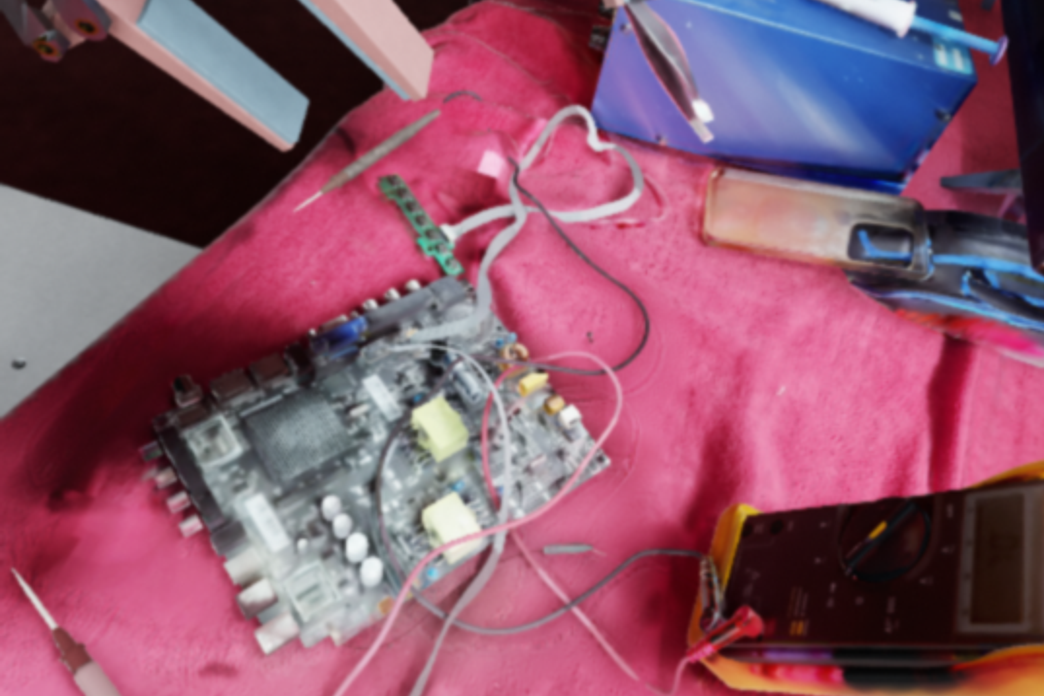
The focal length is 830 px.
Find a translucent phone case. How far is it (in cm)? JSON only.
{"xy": [807, 230], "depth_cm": 60.9}
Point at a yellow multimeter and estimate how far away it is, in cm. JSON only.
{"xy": [1002, 615], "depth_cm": 30.7}
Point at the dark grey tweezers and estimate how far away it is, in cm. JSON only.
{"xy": [650, 37], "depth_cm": 38.0}
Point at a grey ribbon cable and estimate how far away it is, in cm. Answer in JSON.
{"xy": [516, 208], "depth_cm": 56.0}
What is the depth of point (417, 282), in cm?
49.5
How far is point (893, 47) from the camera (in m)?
0.553
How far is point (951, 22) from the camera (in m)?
0.593
